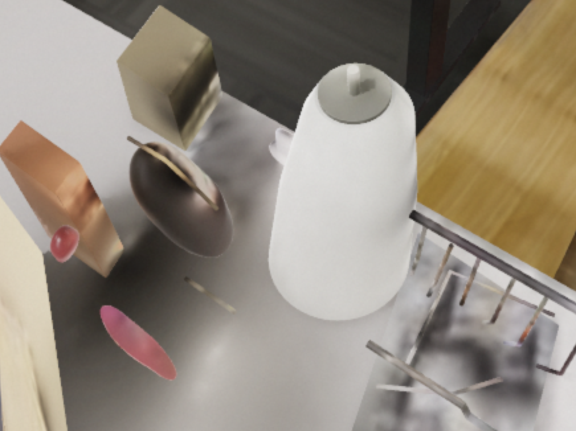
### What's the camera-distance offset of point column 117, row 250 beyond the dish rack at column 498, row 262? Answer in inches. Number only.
5.5

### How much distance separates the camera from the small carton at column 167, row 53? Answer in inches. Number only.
23.6

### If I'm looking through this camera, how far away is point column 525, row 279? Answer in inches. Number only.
17.7

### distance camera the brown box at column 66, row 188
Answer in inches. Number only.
19.6

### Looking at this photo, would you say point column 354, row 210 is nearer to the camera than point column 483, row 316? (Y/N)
Y

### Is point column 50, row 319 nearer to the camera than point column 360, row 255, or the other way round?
point column 360, row 255

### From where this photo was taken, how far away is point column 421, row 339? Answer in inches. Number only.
21.8

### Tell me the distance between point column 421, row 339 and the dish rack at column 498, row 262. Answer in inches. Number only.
4.6

